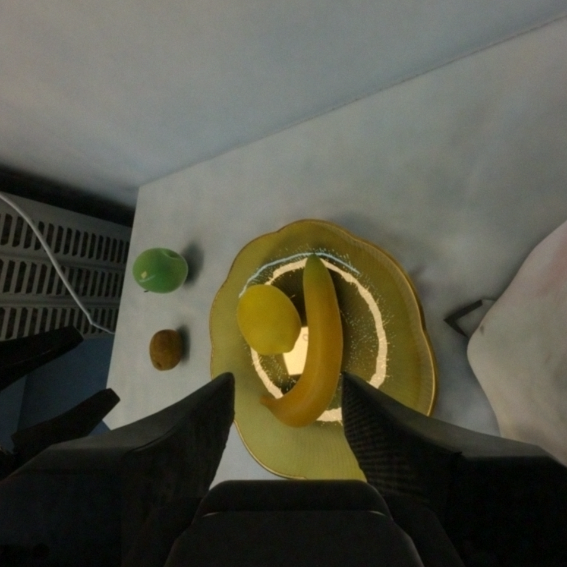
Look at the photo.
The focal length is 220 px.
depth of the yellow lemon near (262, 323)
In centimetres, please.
About 21.0cm
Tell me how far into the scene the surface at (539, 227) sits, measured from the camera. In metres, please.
About 0.152m
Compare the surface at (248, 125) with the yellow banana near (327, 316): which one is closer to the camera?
The yellow banana near (327, 316)
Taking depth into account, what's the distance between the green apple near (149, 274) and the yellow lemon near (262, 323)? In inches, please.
About 8.9in
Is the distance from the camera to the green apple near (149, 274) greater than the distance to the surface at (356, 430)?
Yep
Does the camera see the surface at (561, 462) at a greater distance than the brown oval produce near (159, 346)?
Nope
